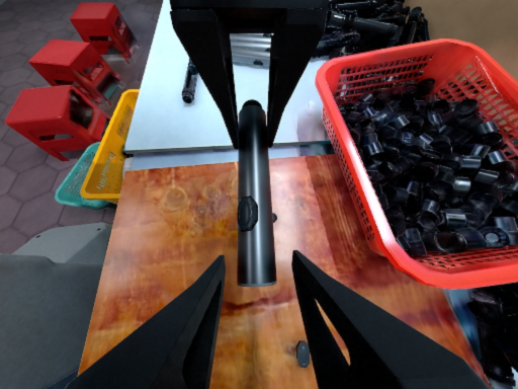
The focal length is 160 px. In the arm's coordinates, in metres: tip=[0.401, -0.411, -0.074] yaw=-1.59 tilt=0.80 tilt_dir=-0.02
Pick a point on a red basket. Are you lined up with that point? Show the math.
Red basket: at (504, 85)
Spot straight below the gripper: (258, 260)
Offset right in the picture ≈ 0.349 m
Offset up in the picture ≈ 0.215 m
Picture right, in the arm's axes = (cos(yaw), sin(yaw)) = (cos(-1.59), sin(-1.59)) = (-0.019, -1.000)
Picture up, in the arm's axes = (-sin(yaw), cos(yaw)) = (1.000, -0.019)
Move = offset right × picture right + offset up × picture up = 0.349 × (-0.019, -1.000) + 0.215 × (1.000, -0.019) = (0.208, -0.353) m
Goal = tip + move = (0.401, -0.411) + (0.208, -0.353) = (0.609, -0.764) m
Length of the move = √(0.208² + (-0.353)²) = 0.410 m
Lined up (within 0.02 m)? 0.410 ≥ 0.02, so no
